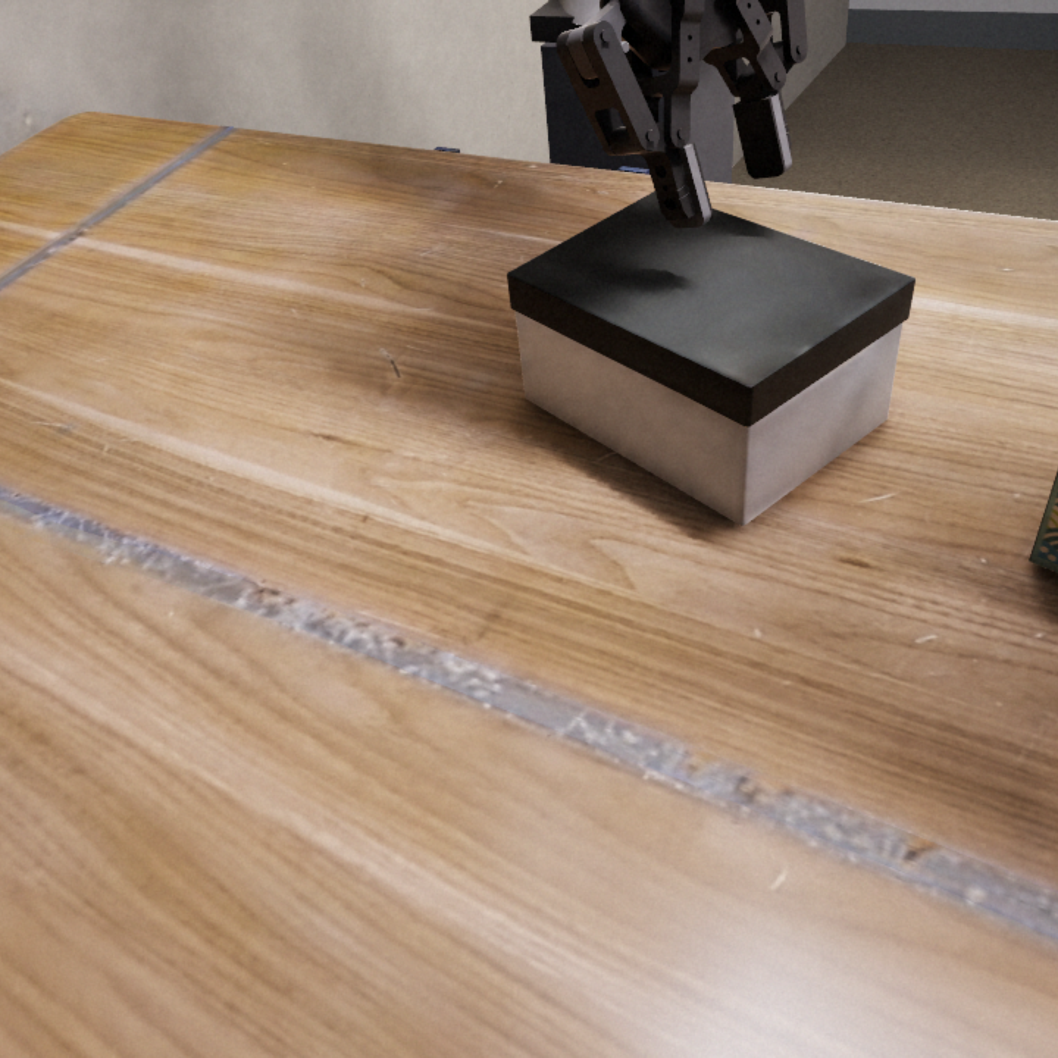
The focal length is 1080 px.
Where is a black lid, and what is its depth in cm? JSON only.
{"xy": [731, 329], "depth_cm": 49.4}
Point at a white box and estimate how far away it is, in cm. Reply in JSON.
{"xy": [656, 428], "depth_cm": 53.2}
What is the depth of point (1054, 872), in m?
0.369
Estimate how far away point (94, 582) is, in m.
0.573
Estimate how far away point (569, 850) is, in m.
0.408
